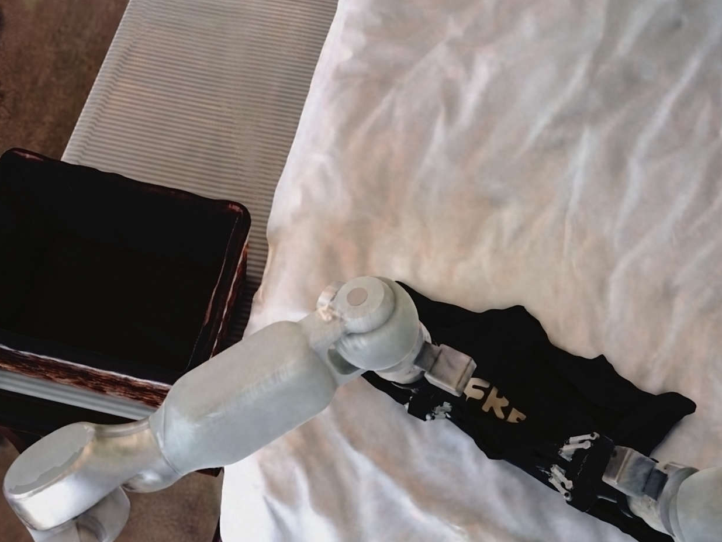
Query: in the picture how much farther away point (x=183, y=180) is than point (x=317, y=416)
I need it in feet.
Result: Approx. 1.3 ft.
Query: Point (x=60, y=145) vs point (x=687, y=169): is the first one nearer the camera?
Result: No.
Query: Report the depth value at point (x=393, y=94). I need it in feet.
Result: Approx. 5.2 ft.
